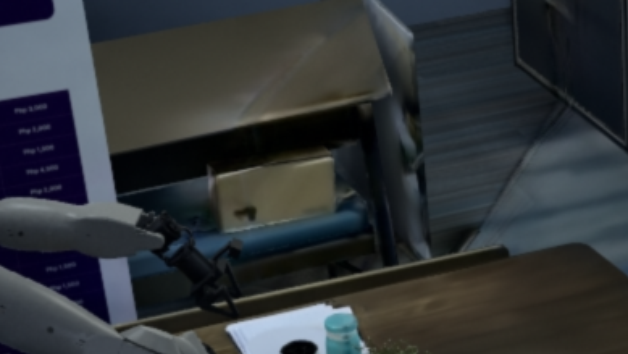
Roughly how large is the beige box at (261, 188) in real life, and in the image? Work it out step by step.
Real size ≈ 34.1 cm
Edge pixels: (209, 197), (334, 178)
Size in pixels = √((334 - 209)² + (197 - 178)²) = 126 px
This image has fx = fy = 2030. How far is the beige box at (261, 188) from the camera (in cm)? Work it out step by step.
Distance = focal length × real size / size in pixels = 2030 × 34.1 / 126 = 549.4 cm
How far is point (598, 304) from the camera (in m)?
4.426
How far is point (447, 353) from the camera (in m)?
4.273
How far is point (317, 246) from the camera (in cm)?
559.9
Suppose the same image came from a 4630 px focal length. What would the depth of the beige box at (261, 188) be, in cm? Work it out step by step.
Distance = focal length × real size / size in pixels = 4630 × 34.1 / 126 = 1253.0 cm
